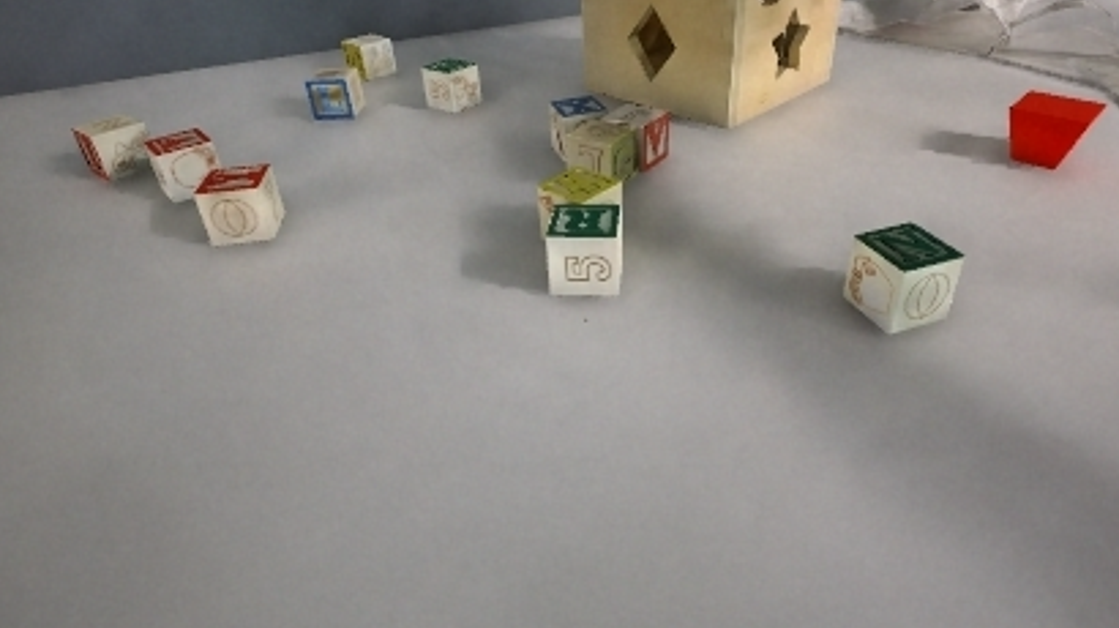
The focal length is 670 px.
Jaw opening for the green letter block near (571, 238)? 3.2 cm
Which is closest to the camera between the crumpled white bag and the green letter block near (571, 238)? the green letter block
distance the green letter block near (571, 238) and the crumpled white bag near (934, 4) 51.3 cm
